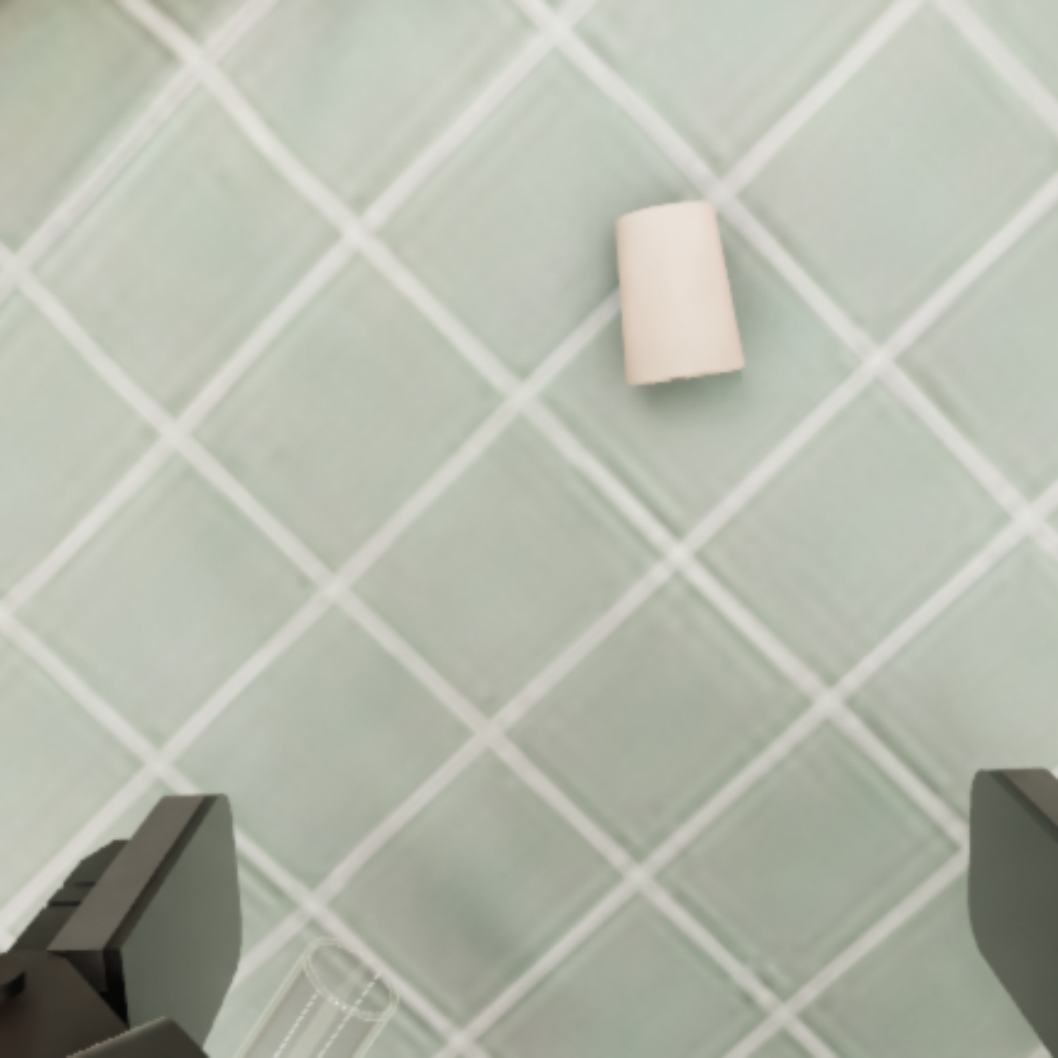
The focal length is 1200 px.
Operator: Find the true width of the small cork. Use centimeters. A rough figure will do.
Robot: 2 cm
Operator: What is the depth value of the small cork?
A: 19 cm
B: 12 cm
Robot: A
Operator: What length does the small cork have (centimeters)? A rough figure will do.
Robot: 3 cm
